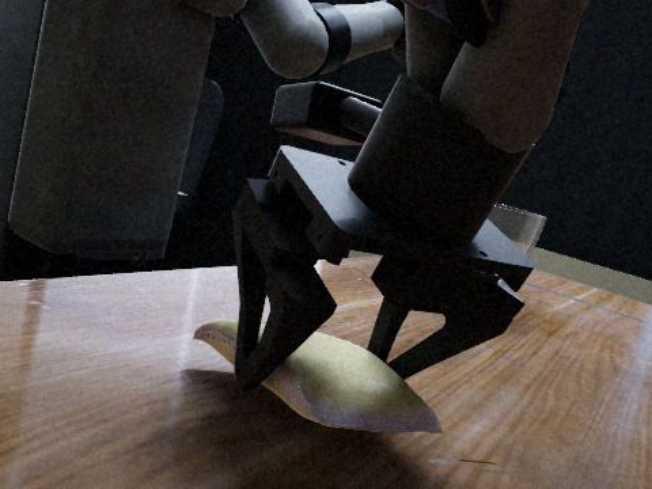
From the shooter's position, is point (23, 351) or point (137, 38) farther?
point (137, 38)

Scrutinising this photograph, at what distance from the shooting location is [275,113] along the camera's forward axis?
0.33 m

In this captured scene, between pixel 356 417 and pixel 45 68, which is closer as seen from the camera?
pixel 356 417

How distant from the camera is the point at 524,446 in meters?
0.34

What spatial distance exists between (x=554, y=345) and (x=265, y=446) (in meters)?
0.40

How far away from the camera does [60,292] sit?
38.8 centimetres

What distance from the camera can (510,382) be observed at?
0.45 meters

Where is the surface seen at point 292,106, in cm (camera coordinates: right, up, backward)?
(-1.6, 6.7, -31.8)

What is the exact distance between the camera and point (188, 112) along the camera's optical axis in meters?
0.73

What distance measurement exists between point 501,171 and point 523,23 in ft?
0.20

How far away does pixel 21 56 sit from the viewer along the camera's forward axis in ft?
2.32

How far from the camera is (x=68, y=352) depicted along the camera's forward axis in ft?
1.01

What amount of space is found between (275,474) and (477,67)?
16.4 cm

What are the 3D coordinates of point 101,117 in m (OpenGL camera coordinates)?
(-0.220, 0.125, -0.632)

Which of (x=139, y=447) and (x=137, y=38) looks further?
(x=137, y=38)

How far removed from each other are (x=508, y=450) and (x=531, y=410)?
76 mm

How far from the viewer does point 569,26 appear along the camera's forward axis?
0.19 meters
